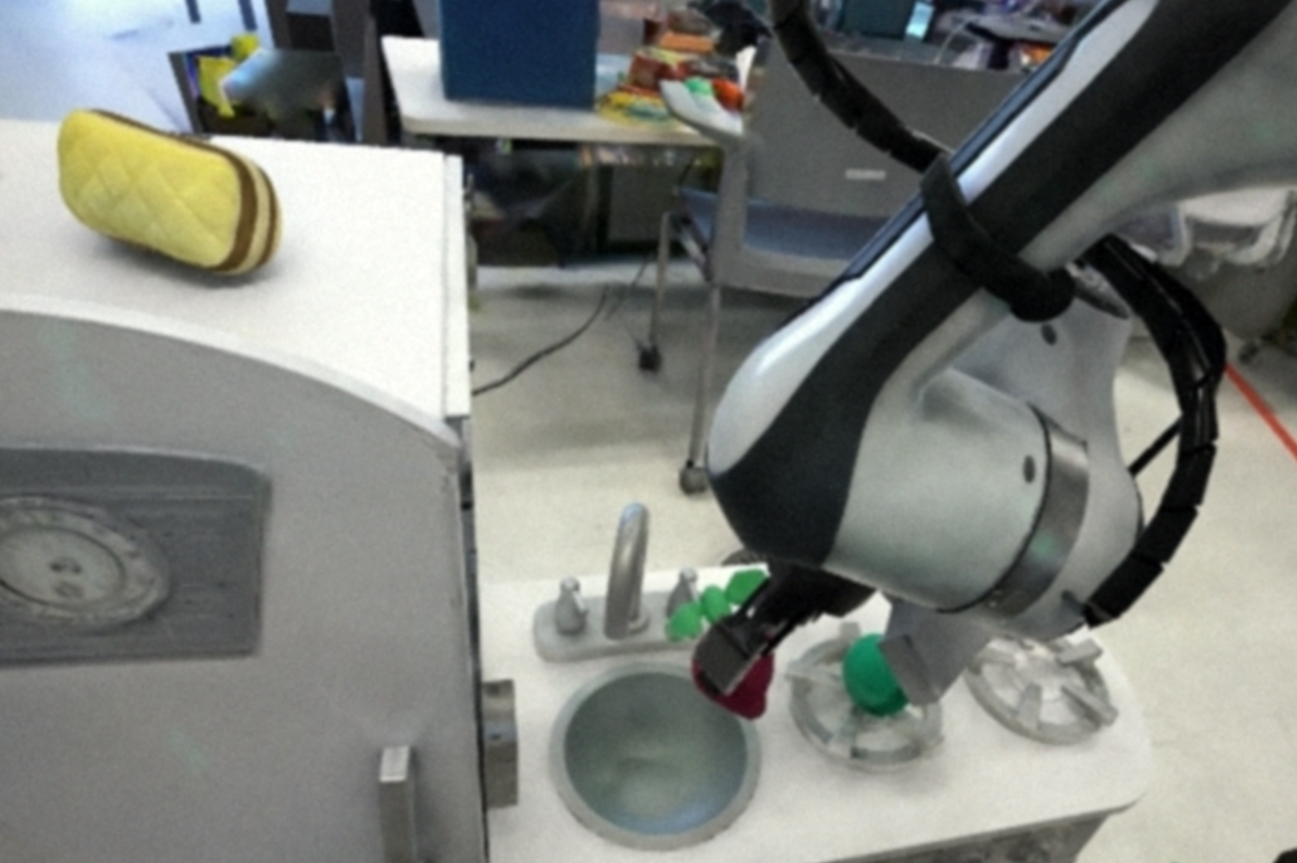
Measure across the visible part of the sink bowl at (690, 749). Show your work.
Real span: about 16.1 cm
Edges: (574, 693), (729, 824)
Span in pixels = sqrt((729 - 574)^2 + (824 - 693)^2) = 203 px
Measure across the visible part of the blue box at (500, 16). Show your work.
Real span: about 27.5 cm
Edges: (436, 13), (597, 21)
Span in pixels = sqrt((597 - 436)^2 + (21 - 13)^2) = 161 px
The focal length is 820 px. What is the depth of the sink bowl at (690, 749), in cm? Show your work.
Distance from the camera = focal length * real span / span in pixels = 820 * 16.1 / 203 = 65.0 cm
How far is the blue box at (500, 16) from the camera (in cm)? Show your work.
Distance from the camera = focal length * real span / span in pixels = 820 * 27.5 / 161 = 140.1 cm
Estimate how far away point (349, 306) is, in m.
0.35
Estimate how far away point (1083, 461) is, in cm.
32.0
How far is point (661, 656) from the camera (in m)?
0.71
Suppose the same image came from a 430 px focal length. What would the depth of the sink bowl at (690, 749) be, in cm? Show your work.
Distance from the camera = focal length * real span / span in pixels = 430 * 16.1 / 203 = 34.1 cm
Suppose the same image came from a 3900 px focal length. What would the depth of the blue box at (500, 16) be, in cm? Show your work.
Distance from the camera = focal length * real span / span in pixels = 3900 * 27.5 / 161 = 666.1 cm
